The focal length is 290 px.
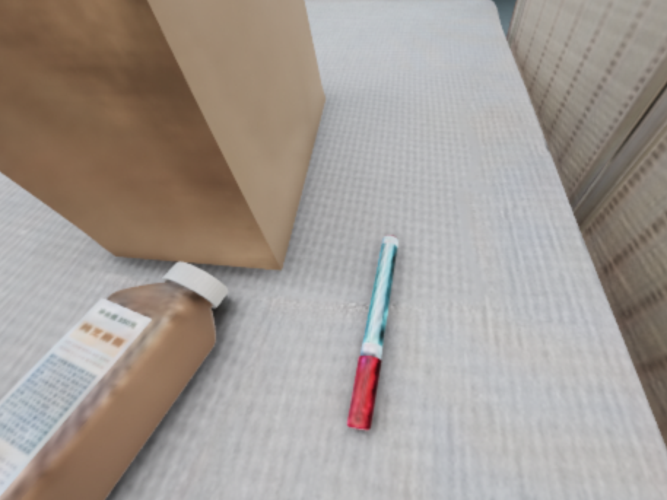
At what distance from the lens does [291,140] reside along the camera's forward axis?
28.7cm

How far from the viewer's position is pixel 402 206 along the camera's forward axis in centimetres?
27.6

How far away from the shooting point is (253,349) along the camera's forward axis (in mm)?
222

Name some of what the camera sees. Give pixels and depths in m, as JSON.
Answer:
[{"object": "marker", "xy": [375, 343], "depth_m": 0.189}, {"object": "brown bottle", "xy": [60, 475], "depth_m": 0.159}]

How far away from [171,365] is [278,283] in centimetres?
8.8

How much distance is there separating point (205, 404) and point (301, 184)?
0.207 metres

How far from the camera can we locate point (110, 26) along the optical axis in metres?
0.140

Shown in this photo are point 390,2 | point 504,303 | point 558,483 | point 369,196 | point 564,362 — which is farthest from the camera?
point 390,2

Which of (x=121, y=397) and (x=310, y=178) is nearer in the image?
(x=121, y=397)

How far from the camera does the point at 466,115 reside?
1.138 feet

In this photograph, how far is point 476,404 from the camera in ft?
0.544

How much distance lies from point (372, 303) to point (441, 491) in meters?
0.116

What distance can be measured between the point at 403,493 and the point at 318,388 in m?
0.077

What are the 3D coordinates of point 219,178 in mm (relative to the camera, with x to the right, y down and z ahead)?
(-63, -43, 192)

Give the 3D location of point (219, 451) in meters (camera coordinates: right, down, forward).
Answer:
(-0.064, 0.122, 0.188)

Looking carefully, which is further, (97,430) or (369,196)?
(369,196)

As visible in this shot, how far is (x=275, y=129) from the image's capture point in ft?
0.824

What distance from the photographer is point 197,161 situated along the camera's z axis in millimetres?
185
